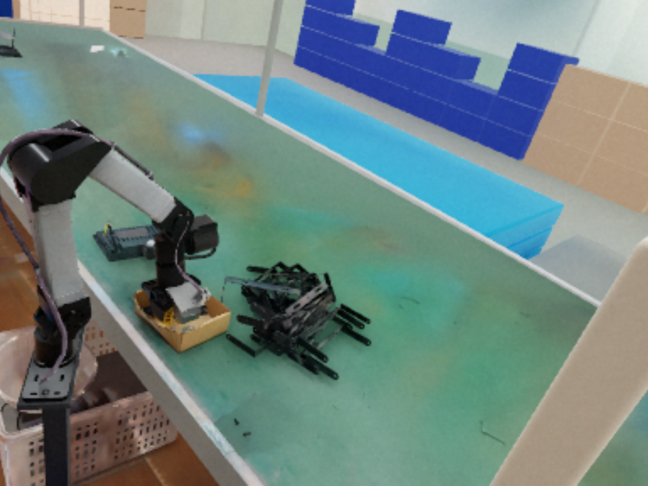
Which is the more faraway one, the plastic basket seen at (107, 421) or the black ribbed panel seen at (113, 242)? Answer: plastic basket
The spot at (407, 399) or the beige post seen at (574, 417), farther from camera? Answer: spot at (407, 399)
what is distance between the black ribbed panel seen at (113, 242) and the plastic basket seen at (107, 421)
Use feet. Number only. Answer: 2
